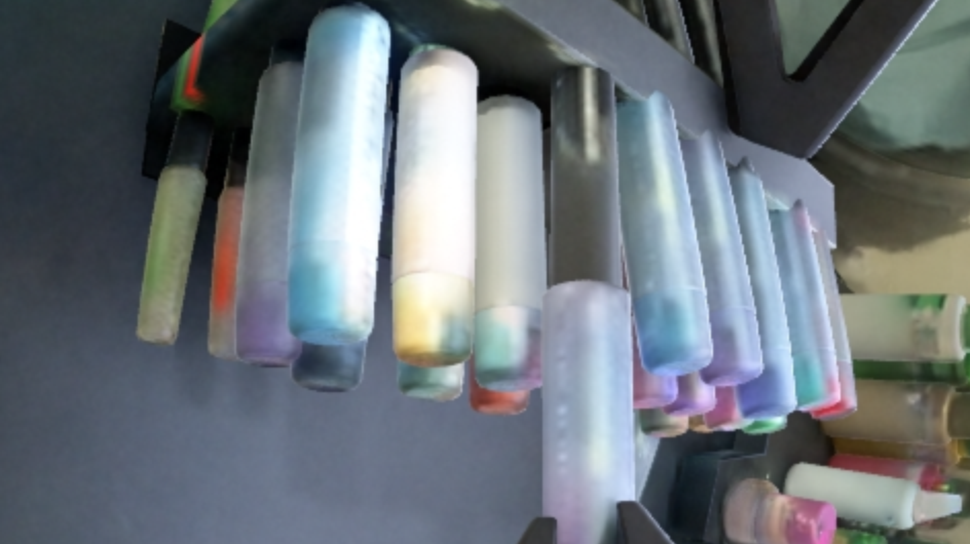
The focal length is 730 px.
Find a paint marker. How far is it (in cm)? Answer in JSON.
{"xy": [574, 372], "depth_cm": 9.8}
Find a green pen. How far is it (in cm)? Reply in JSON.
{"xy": [163, 319], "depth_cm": 13.8}
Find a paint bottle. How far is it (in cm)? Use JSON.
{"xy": [917, 423], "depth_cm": 36.8}
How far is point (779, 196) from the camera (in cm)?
16.1
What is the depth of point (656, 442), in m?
0.33
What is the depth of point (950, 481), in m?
0.38
